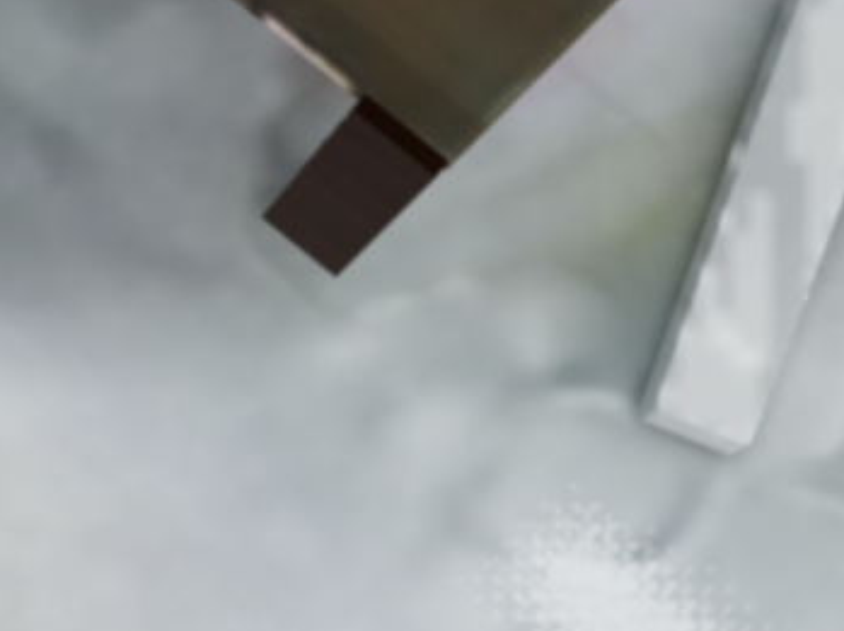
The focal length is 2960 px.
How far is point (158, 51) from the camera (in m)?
1.707
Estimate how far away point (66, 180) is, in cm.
168.3
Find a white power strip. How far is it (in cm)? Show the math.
Position in the image: (719, 397)
Endpoints: (716, 193), (829, 236)
Apparent size = sqrt((829 - 716)^2 + (236 - 193)^2) = 121 px
Physical size: about 6.9 cm
Distance from the camera = focal length * physical size / apparent size = 2960 * 6.9 / 121 = 168.8 cm
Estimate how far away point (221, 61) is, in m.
1.712
